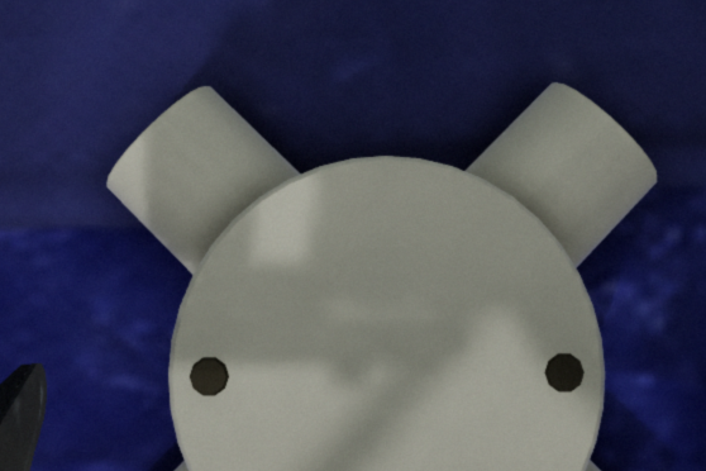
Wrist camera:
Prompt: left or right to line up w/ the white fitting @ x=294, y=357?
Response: left

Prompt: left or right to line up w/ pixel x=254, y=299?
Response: left

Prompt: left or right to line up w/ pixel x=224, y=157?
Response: left

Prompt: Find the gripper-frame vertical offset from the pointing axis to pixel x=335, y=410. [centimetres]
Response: down: 2.2

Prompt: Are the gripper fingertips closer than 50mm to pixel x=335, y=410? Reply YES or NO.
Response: YES

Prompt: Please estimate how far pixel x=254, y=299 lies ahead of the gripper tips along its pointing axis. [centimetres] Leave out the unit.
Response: 2.3

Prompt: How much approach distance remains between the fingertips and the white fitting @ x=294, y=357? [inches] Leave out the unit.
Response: 0.7

